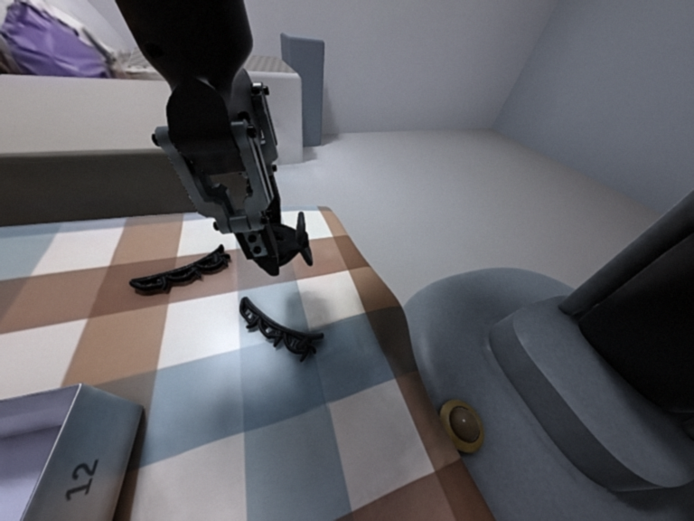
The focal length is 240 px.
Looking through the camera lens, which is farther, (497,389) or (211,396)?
(497,389)

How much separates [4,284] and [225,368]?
24.0 cm

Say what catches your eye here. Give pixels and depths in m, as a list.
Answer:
- long black hair clip (260,317): 0.230 m

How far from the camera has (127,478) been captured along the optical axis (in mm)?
154

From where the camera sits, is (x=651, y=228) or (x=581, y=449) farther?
(x=581, y=449)

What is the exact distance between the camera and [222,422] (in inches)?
7.05

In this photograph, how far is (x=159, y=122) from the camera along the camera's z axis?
0.397 meters

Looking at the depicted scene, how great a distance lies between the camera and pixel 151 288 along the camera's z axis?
0.239 metres

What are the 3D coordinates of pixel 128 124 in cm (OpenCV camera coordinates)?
(-35.1, -21.9, 37.9)

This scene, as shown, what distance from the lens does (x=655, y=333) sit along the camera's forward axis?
0.258 metres

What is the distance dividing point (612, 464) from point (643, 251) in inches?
9.97

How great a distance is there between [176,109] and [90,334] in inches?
9.16

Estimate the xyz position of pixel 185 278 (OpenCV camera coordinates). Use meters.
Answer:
(-0.172, 0.019, 0.250)

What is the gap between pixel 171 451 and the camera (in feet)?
0.541

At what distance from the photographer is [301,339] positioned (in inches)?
8.59

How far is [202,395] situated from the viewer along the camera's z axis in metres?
0.189

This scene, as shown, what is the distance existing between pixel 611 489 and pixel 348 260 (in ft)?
1.468

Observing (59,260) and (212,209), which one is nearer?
(212,209)
